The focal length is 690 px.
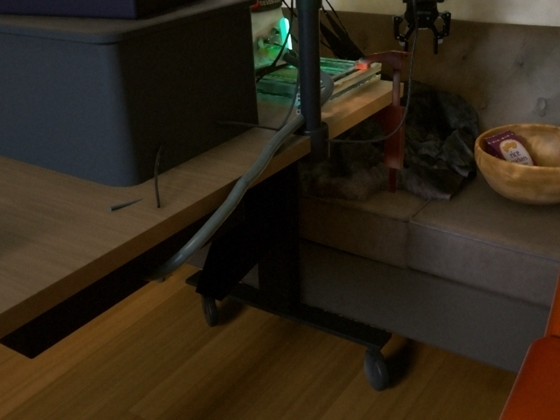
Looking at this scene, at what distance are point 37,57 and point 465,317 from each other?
3.481 feet

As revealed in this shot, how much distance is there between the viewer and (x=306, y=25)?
107.0 cm

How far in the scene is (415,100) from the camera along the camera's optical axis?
1940mm

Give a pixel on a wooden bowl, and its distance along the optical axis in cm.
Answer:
[558, 174], 142.1 cm

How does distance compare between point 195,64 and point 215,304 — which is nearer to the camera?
point 195,64

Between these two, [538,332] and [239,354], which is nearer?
[538,332]

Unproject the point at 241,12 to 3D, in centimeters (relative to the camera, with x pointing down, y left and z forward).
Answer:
(-31.8, 6.3, 110.6)

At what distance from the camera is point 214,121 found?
3.578ft

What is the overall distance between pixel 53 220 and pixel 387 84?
78.2cm

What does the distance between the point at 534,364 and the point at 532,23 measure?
131.5 cm

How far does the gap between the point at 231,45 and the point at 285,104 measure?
232 mm

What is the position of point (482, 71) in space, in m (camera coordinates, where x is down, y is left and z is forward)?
(-0.393, -0.575, 1.964)

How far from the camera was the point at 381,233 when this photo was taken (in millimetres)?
1580

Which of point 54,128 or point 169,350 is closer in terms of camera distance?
point 54,128

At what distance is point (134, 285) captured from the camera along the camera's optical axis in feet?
3.32

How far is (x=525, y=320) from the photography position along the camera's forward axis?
146.7 centimetres

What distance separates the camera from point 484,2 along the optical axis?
2074mm

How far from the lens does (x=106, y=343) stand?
1.92 metres
